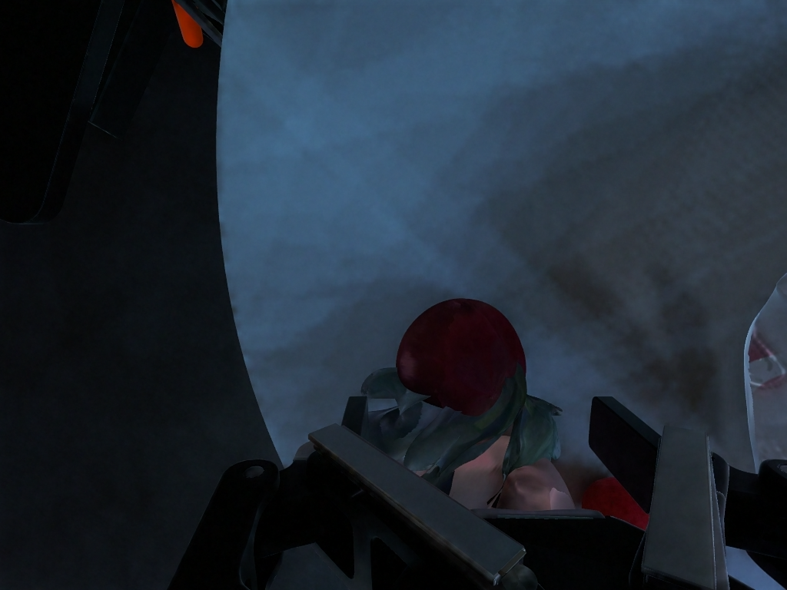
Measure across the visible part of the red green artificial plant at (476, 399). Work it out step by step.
Actual span ≈ 8.7 cm
Endpoints: (418, 470), (521, 346)
Span in pixels = √((521 − 418)² + (470 − 346)²) = 161 px
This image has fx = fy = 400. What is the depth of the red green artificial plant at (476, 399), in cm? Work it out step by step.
Depth = focal length × actual span / span in pixels = 400 × 8.7 / 161 = 21.6 cm
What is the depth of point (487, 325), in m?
0.211
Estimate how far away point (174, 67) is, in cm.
91.8
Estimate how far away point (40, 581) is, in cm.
120.0
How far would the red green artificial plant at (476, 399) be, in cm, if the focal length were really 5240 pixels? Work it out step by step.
Depth = focal length × actual span / span in pixels = 5240 × 8.7 / 161 = 283.2 cm
